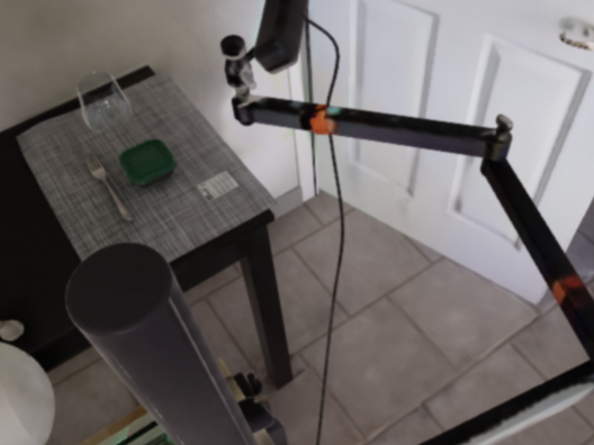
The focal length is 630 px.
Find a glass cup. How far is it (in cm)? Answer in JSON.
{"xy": [98, 109], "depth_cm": 115.4}
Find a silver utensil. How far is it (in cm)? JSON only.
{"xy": [3, 328], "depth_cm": 98.5}
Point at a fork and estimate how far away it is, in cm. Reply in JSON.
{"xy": [101, 175], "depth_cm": 116.2}
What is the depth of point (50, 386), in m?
0.526
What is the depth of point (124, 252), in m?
0.173
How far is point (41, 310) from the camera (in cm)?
100.4
